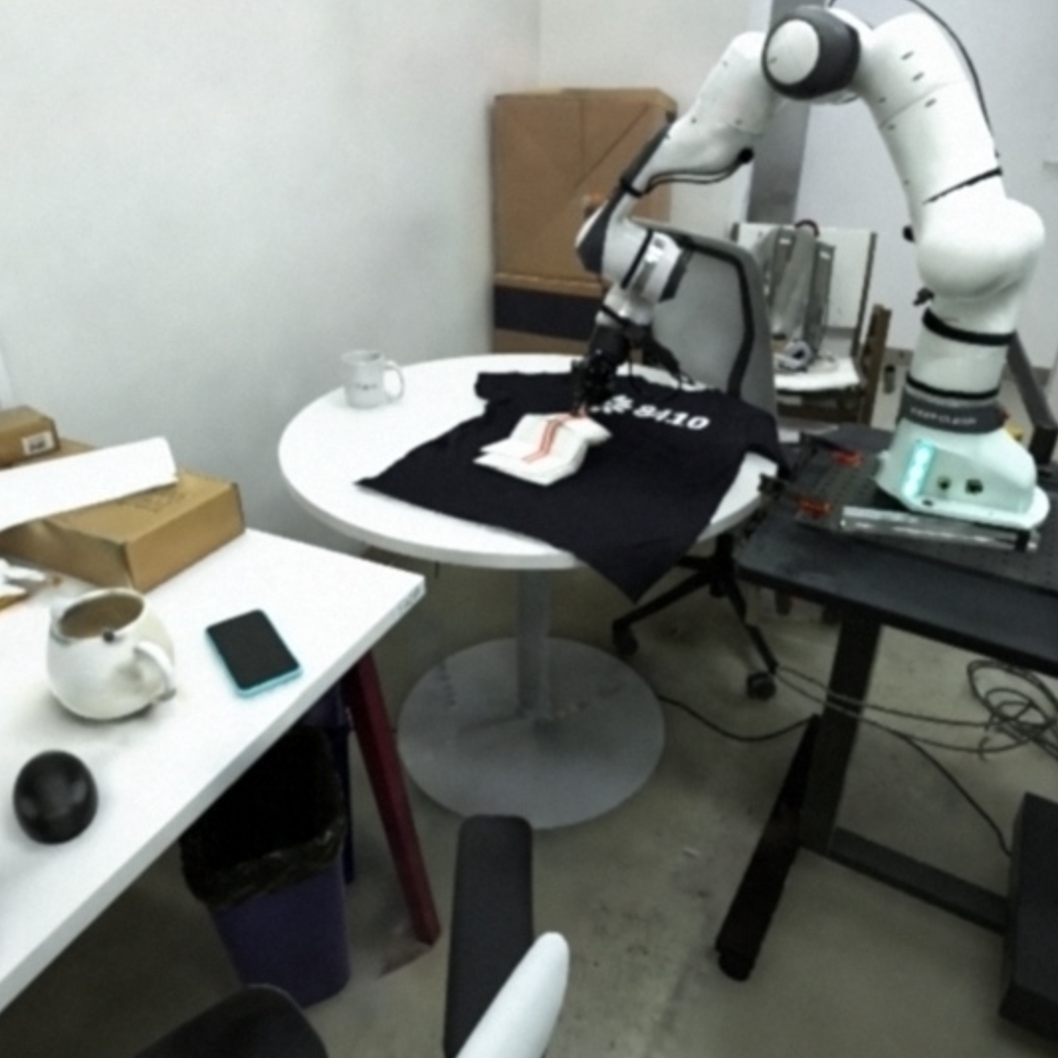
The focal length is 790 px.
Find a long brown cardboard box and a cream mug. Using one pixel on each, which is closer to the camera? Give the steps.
Long brown cardboard box: pixel (88, 535), depth ~ 96.7 cm
Cream mug: pixel (107, 678), depth ~ 76.0 cm
Comparison: 76.0 < 96.7
Closer to the camera: cream mug
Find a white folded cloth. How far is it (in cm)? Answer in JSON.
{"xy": [561, 454], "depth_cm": 132.0}
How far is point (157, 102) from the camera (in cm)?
142.1
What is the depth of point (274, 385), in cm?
183.0
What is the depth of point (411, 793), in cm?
164.5
